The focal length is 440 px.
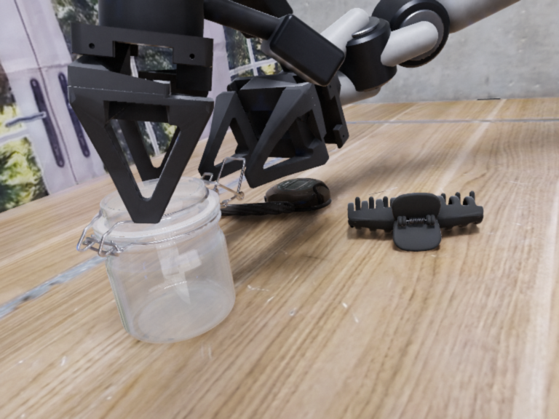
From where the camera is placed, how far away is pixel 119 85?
204mm

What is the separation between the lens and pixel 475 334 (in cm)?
25.2

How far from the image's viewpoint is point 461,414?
0.662 feet

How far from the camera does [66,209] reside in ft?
1.86

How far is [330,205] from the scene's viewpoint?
1.537 feet

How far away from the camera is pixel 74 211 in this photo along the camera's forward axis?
55.5 cm

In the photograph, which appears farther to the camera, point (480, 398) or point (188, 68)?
point (188, 68)

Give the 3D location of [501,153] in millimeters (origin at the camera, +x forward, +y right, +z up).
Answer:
(567, 287, 72)

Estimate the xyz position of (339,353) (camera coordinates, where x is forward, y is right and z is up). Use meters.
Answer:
(0.250, 0.034, -0.082)

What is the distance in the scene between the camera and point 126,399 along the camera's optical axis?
0.24m

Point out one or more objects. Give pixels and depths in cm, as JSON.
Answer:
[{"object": "clear jar", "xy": [178, 289], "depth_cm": 26.2}]

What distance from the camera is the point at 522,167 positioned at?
508 mm

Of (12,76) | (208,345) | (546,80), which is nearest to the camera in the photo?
(208,345)

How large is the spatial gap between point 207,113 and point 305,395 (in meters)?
0.15

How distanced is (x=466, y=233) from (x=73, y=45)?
319 millimetres

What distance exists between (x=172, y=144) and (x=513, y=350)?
243 mm

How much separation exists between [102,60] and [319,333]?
0.20 meters

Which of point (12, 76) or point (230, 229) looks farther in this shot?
point (12, 76)
